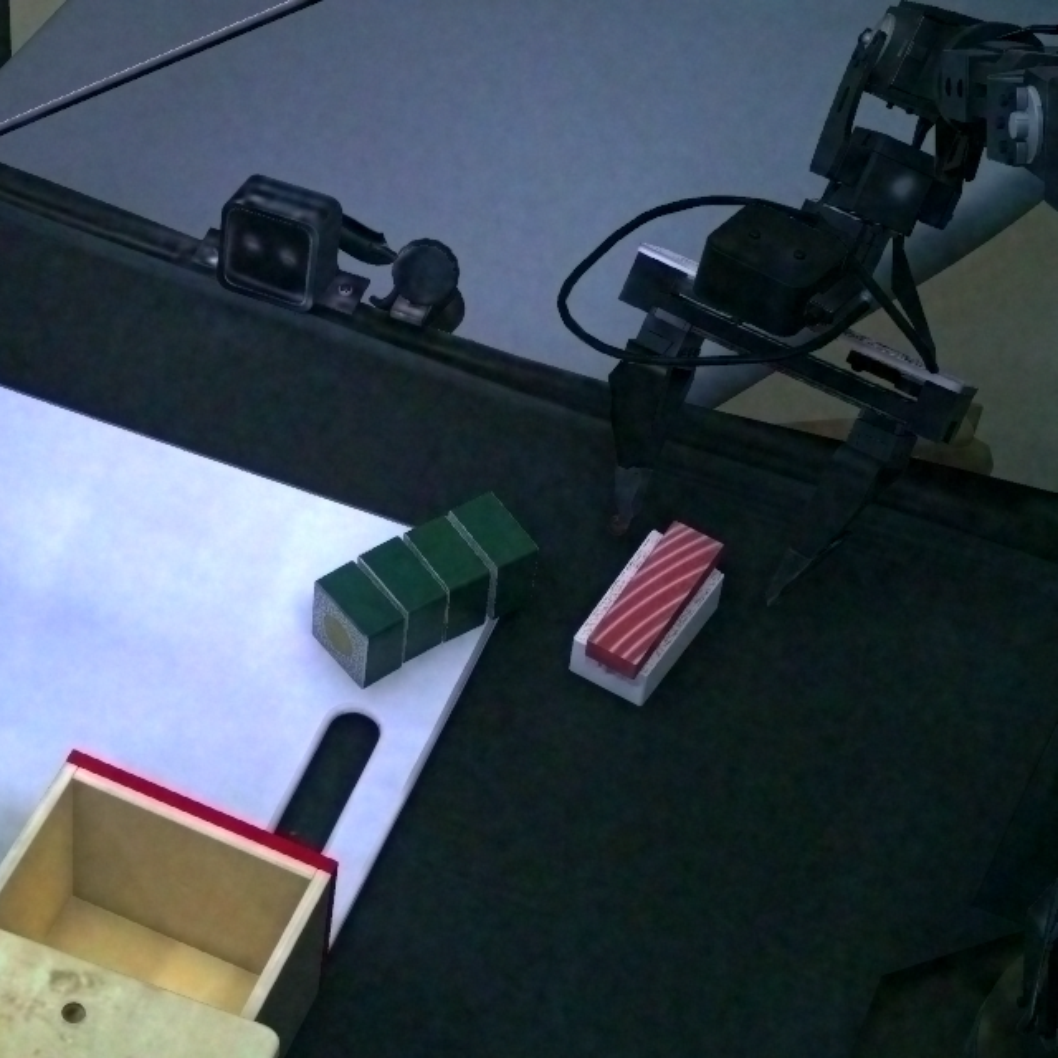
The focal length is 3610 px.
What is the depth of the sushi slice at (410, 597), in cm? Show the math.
Physical span: about 5.0 cm
Opposite edges: (385, 542), (433, 647)
Span in the image = sqrt((433 - 385)^2 + (647 - 542)^2) = 115 px
Depth = focal length * physical span / span in the image = 3610 * 5.0 / 115 = 157.0 cm
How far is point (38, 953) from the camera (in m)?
1.309
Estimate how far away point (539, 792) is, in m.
1.489
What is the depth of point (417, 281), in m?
1.635
